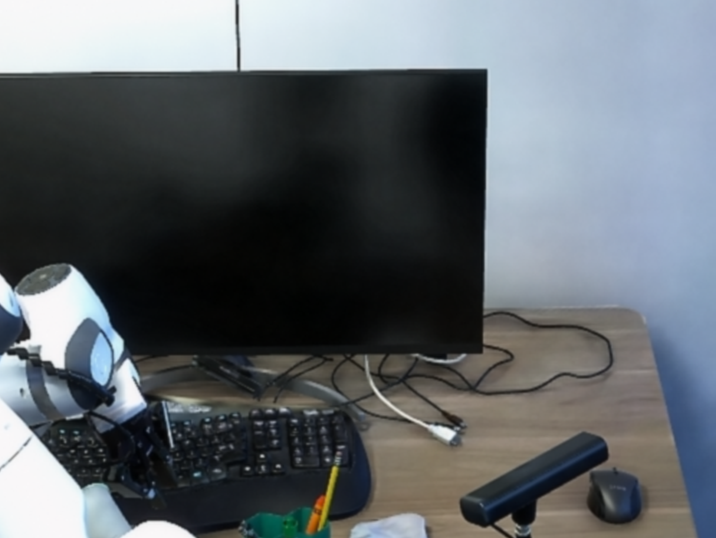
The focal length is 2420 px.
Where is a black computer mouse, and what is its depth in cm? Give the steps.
Pixel: (618, 501)
Edges: (588, 496), (640, 496)
Apparent span = 640 − 588 = 52 px
Real span ≈ 6.7 cm
Depth = focal length × real span / apparent span = 2420 × 6.7 / 52 = 311.8 cm
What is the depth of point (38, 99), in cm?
312.7
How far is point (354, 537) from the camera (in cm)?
307.9
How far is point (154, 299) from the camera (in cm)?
326.2
